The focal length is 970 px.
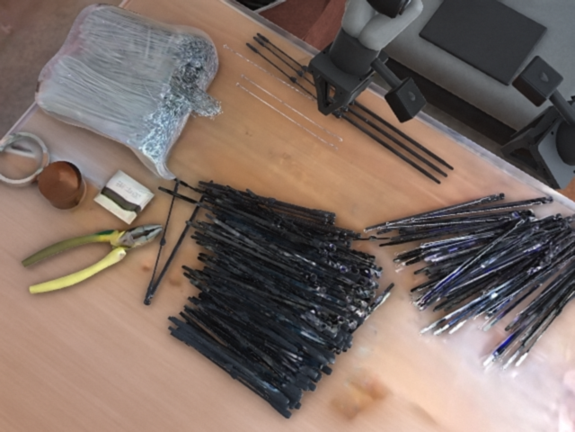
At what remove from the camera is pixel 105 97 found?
1297mm

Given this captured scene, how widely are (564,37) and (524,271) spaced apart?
76.2 cm

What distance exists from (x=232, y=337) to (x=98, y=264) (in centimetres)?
20.6

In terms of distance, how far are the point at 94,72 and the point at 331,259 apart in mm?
416

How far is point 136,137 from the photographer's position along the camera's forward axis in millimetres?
1273

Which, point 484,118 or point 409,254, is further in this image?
point 484,118

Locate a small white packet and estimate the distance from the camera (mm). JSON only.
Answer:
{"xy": [130, 199], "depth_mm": 1312}

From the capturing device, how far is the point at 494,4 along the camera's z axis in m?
1.875

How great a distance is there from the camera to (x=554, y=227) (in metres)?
1.269

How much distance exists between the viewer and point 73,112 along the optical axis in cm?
129.8

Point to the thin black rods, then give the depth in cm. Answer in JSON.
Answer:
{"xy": [414, 253], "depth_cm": 127.8}

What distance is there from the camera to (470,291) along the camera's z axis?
4.118 feet

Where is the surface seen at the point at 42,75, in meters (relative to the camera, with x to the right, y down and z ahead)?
(-0.336, -0.193, 1.328)

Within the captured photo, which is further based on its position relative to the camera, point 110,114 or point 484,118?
point 484,118

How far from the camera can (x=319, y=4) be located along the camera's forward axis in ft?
5.507

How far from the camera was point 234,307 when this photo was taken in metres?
1.250

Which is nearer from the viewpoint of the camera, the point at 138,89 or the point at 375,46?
the point at 375,46

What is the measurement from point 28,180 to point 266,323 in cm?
38.8

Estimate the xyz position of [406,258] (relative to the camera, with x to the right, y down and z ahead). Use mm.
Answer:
(157, 56, 1277)
